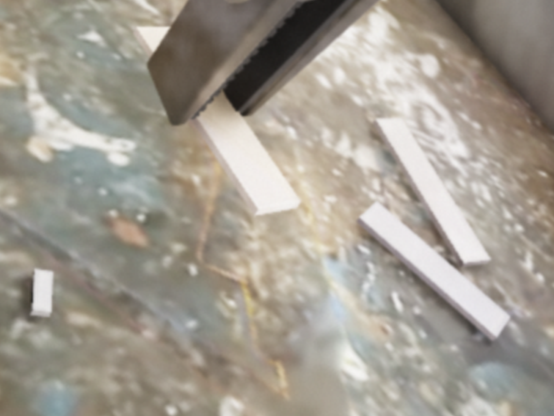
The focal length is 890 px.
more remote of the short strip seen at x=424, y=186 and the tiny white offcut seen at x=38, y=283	the short strip
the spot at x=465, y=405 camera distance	31.1cm
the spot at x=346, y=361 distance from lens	30.1cm
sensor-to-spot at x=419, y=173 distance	38.3cm
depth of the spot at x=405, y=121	41.0cm
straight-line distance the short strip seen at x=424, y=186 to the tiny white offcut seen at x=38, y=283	17.7cm
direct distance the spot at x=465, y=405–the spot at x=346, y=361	4.7cm
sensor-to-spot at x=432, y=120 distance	42.0cm
